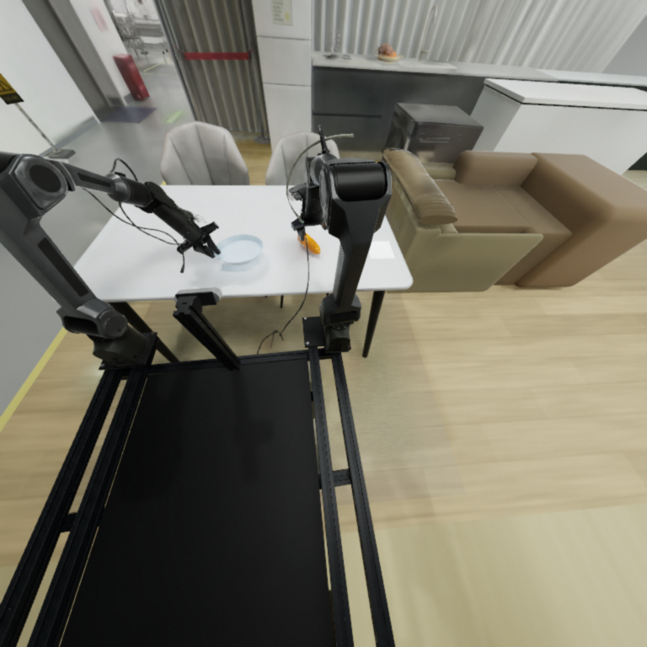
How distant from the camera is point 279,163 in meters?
1.171

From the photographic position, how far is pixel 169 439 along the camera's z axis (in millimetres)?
531

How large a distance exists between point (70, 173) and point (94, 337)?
0.337 meters

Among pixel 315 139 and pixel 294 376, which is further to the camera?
pixel 315 139

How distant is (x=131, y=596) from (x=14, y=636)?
0.180 meters

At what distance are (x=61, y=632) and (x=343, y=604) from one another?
0.508 metres

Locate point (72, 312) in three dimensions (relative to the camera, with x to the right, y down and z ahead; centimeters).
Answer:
(-53.0, -2.2, 43.5)

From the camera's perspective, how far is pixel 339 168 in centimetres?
28.2

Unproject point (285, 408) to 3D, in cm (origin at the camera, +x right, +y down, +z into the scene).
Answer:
(-10.8, 24.0, 58.2)

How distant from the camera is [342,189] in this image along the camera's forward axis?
0.285 meters

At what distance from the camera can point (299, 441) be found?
54.0cm

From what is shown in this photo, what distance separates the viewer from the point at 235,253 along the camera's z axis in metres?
0.771

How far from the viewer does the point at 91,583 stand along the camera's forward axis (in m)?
0.399

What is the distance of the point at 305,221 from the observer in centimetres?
62.6

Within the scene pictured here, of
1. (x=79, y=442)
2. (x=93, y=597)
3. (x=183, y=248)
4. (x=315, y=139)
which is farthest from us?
(x=315, y=139)

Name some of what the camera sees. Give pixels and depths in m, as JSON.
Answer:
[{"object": "light blue plate", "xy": [238, 250], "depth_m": 0.784}]

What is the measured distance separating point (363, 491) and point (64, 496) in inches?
25.91

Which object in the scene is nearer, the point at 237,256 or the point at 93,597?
the point at 93,597
